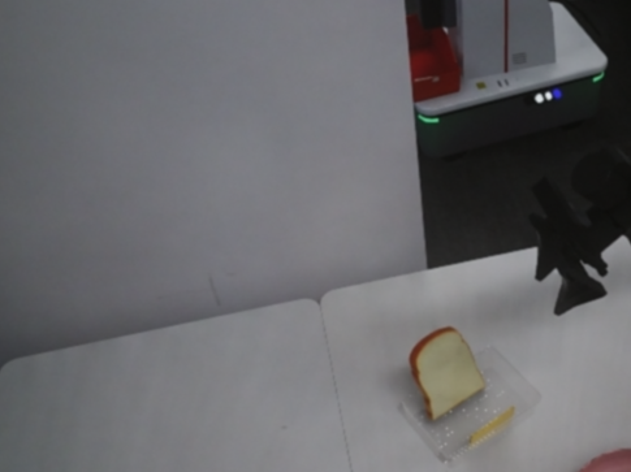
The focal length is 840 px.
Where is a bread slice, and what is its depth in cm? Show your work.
Location: (458, 371)
Edge pixels: (416, 383), (473, 358)
Apparent size = √((473 − 416)² + (383 − 358)²) = 62 px
Actual size ≈ 10.6 cm
Distance from the camera = focal length × actual size ÷ apparent size = 840 × 10.6 ÷ 62 = 143.6 cm
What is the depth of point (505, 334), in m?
1.492
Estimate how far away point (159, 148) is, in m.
1.283
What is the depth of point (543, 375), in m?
1.429
